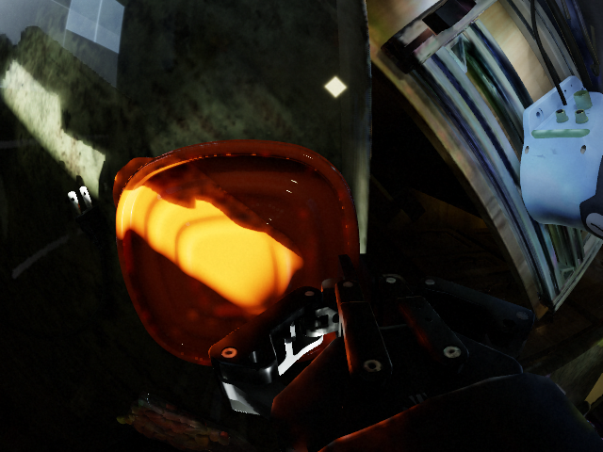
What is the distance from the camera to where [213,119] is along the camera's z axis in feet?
0.497

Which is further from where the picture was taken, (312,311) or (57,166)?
(57,166)

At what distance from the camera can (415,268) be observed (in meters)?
0.721

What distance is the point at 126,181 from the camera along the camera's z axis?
0.483 feet

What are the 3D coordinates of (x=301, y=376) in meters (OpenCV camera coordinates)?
(0.000, 0.046, 0.075)

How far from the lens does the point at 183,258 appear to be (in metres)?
0.163

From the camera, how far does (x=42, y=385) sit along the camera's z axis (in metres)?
0.221

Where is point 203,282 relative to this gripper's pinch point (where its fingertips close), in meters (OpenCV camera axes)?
(-0.097, 0.010, 0.001)

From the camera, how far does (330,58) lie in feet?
0.474

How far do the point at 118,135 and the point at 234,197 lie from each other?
96 mm

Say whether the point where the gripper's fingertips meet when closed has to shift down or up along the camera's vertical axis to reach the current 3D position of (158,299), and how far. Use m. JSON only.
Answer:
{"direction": "down", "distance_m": 0.026}

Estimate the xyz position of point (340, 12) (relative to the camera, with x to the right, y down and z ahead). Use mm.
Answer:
(25, -135, 135)

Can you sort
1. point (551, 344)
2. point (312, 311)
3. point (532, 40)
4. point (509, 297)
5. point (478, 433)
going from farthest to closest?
point (509, 297), point (551, 344), point (532, 40), point (312, 311), point (478, 433)

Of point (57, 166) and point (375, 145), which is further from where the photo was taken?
point (375, 145)

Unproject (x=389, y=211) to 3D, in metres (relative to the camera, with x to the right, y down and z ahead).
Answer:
(0.376, -0.062, 1.127)

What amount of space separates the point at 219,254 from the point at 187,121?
0.086m

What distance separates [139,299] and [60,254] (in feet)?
0.313

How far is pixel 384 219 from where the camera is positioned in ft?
3.730

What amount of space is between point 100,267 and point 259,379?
0.177 m

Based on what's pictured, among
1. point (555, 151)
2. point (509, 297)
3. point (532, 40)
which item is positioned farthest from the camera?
point (509, 297)

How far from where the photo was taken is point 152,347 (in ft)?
0.645

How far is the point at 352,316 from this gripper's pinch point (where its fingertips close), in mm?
80

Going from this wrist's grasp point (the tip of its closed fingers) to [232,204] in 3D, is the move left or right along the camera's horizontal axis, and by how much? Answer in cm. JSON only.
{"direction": "left", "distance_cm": 7.3}

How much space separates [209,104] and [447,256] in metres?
0.810

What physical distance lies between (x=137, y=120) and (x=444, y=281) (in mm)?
203

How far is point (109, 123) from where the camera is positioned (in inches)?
5.76
